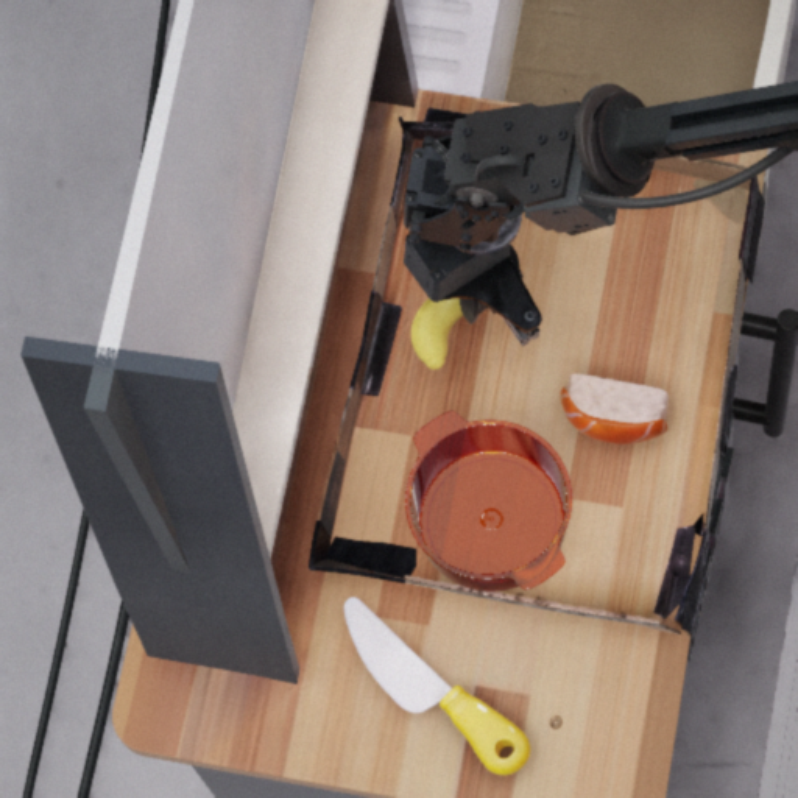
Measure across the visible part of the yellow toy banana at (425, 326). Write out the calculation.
Physical size ≈ 2.0 cm
Opposite edges: (413, 321), (448, 335)
Size in pixels = sqrt((448 - 413)^2 + (335 - 321)^2) = 38 px
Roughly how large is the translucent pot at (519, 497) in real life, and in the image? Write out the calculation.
Physical size ≈ 8.9 cm
Opposite edges: (476, 590), (500, 420)
Size in pixels = sqrt((500 - 476)^2 + (590 - 420)^2) = 172 px
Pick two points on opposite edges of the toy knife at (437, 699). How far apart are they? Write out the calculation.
Physical size ≈ 12.0 cm
Opposite edges: (347, 627), (521, 767)
Size in pixels = sqrt((521 - 347)^2 + (767 - 627)^2) = 223 px
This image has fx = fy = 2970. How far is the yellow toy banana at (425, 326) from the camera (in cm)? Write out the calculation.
Distance from the camera = focal length * physical size / size in pixels = 2970 * 2.0 / 38 = 156.3 cm
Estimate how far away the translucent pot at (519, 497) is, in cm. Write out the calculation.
Distance from the camera = focal length * physical size / size in pixels = 2970 * 8.9 / 172 = 153.7 cm
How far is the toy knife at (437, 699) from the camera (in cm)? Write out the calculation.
Distance from the camera = focal length * physical size / size in pixels = 2970 * 12.0 / 223 = 159.8 cm
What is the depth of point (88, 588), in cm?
212.5
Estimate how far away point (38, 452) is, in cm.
216.0
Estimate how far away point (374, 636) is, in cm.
154.6
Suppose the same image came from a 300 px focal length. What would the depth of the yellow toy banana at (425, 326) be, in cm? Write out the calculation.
Distance from the camera = focal length * physical size / size in pixels = 300 * 2.0 / 38 = 15.8 cm
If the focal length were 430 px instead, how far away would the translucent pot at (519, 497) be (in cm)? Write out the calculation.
Distance from the camera = focal length * physical size / size in pixels = 430 * 8.9 / 172 = 22.2 cm
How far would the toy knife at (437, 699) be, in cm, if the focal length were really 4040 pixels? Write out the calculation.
Distance from the camera = focal length * physical size / size in pixels = 4040 * 12.0 / 223 = 217.4 cm
